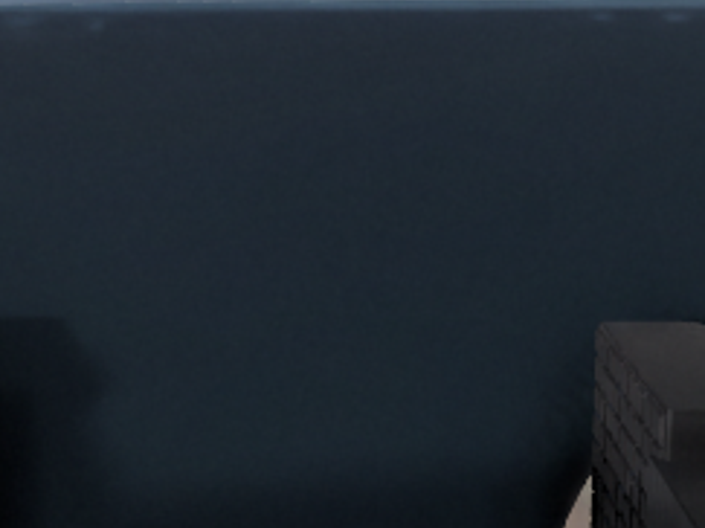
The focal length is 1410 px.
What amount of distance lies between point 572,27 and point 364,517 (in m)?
0.075

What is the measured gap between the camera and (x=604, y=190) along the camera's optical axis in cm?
12.2

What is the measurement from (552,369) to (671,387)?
0.062 ft

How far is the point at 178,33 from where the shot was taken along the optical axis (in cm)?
14.8

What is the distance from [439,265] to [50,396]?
0.032m

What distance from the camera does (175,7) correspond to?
0.502ft

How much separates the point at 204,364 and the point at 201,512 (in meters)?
0.015

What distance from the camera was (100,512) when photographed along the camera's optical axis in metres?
0.091

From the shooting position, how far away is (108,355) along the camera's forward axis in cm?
10.3

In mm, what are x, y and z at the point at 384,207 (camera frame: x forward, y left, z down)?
(120, -3, -5)

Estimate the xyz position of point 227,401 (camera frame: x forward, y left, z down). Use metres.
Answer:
(0.099, 0.009, 0.010)

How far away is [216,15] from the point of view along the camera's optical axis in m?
0.151

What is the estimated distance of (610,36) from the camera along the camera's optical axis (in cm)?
14.7

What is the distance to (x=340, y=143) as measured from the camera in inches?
5.07

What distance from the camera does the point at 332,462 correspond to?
95 mm

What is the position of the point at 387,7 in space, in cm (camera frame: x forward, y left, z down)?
(15.3, -0.4, -2.8)
